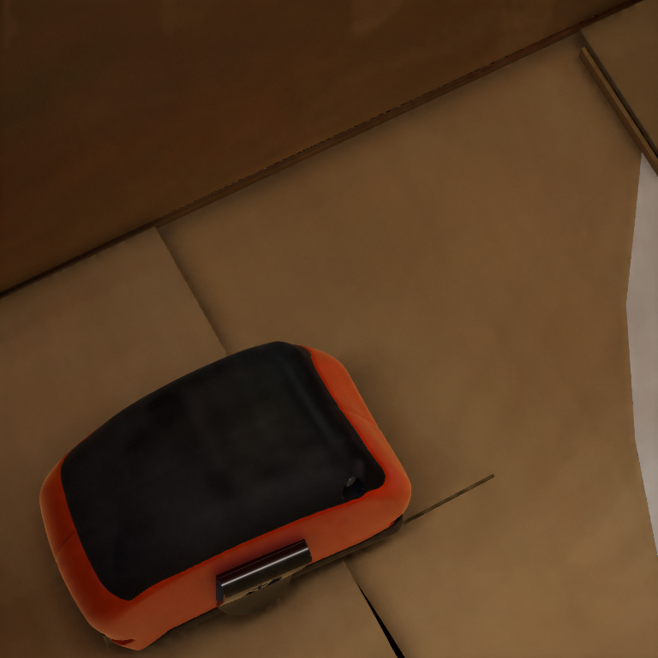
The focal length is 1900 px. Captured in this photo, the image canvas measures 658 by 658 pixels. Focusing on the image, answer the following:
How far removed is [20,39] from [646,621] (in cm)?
21.0

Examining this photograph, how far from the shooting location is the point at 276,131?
0.483 m

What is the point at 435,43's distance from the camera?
48.3cm

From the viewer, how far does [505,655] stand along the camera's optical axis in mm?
465

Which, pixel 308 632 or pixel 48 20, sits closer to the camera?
pixel 48 20

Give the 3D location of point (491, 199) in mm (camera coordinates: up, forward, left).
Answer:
(35, 506, -43)

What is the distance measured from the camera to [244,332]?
49.2 cm

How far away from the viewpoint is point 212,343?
1.592 ft

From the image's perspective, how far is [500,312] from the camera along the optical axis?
19.50 inches

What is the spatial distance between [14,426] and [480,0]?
158mm

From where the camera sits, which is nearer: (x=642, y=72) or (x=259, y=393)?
(x=259, y=393)

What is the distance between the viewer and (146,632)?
0.437 m

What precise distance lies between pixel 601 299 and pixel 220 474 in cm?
14.5

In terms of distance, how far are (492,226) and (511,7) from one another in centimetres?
5.8

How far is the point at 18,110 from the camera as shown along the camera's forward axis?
0.409 metres

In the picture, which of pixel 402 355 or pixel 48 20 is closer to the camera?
pixel 48 20

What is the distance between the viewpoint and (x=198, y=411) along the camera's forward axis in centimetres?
40.0

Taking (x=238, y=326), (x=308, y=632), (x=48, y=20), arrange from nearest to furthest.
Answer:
(x=48, y=20) → (x=308, y=632) → (x=238, y=326)

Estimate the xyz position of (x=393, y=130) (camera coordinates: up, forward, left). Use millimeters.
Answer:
(54, 512, -17)

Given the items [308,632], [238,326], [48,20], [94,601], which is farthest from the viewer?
[238,326]

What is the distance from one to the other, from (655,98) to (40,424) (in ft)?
0.606

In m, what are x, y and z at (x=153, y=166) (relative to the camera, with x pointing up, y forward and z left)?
(0.040, 0.467, 0.043)

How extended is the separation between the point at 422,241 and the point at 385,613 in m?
0.100
